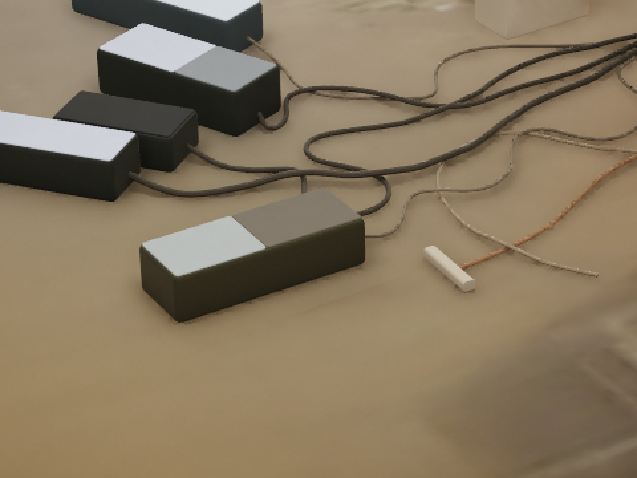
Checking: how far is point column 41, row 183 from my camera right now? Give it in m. 1.64
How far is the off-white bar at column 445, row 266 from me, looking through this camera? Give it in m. 1.54
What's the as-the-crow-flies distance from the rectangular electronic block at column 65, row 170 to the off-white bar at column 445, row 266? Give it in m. 0.25
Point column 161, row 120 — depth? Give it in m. 1.67
